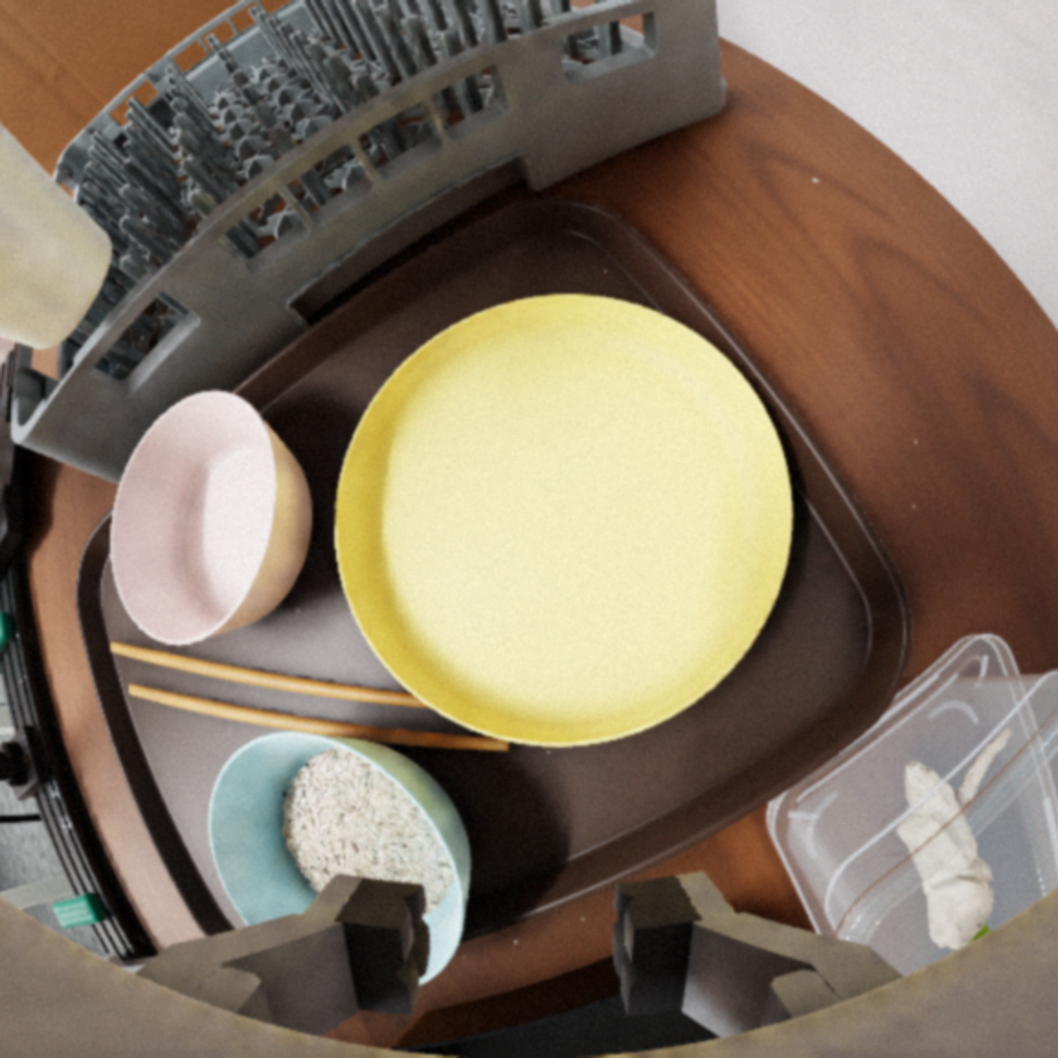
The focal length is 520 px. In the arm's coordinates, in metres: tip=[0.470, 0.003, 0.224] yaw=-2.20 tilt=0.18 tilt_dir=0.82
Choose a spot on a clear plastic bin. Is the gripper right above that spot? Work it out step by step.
Clear plastic bin: pixel (998, 728)
Where the gripper would land: (582, 747)
Offset right in the picture: about 0.141 m
Offset up in the picture: about 0.006 m
Picture right, in the arm's axes = (cos(yaw), sin(yaw)) = (cos(-2.20), sin(-2.20)) = (-0.589, -0.808)
Picture up, in the arm's axes = (-sin(yaw), cos(yaw)) = (0.808, -0.589)
Move = offset right * picture right + offset up * picture up = 0.141 * (-0.589, -0.808) + 0.006 * (0.808, -0.589) = (-0.078, -0.117) m
Target = tip + move = (0.470, 0.003) + (-0.078, -0.117) = (0.392, -0.114) m
Length of the move = sqrt((-0.078)^2 + (-0.117)^2) = 0.141 m
Lined up (within 0.02 m)? 0.141 >= 0.02, so no
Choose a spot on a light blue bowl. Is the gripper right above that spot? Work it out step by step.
Light blue bowl: pixel (247, 801)
Where the gripper would land: (582, 747)
Offset right in the picture: about -0.147 m
Offset up in the picture: about -0.034 m
Picture right, in the arm's axes = (cos(yaw), sin(yaw)) = (cos(-2.20), sin(-2.20)) = (-0.589, -0.808)
Picture up, in the arm's axes = (-sin(yaw), cos(yaw)) = (0.808, -0.589)
Move = offset right * picture right + offset up * picture up = -0.147 * (-0.589, -0.808) + (-0.034) * (0.808, -0.589) = (0.059, 0.139) m
Target = tip + move = (0.470, 0.003) + (0.059, 0.139) = (0.529, 0.142) m
Length of the move = sqrt(0.059^2 + 0.139^2) = 0.151 m
Lined up (within 0.02 m)? 0.151 >= 0.02, so no
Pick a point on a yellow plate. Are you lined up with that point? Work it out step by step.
Yellow plate: pixel (640, 471)
Where the gripper would land: (582, 747)
Offset right in the picture: about 0.027 m
Offset up in the picture: about 0.112 m
Picture right, in the arm's axes = (cos(yaw), sin(yaw)) = (cos(-2.20), sin(-2.20)) = (-0.589, -0.808)
Picture up, in the arm's axes = (-sin(yaw), cos(yaw)) = (0.808, -0.589)
Move = offset right * picture right + offset up * picture up = 0.027 * (-0.589, -0.808) + 0.112 * (0.808, -0.589) = (0.075, -0.088) m
Target = tip + move = (0.470, 0.003) + (0.075, -0.088) = (0.545, -0.085) m
Length of the move = sqrt(0.075^2 + (-0.088)^2) = 0.116 m
Lined up (within 0.02 m)? 0.116 >= 0.02, so no
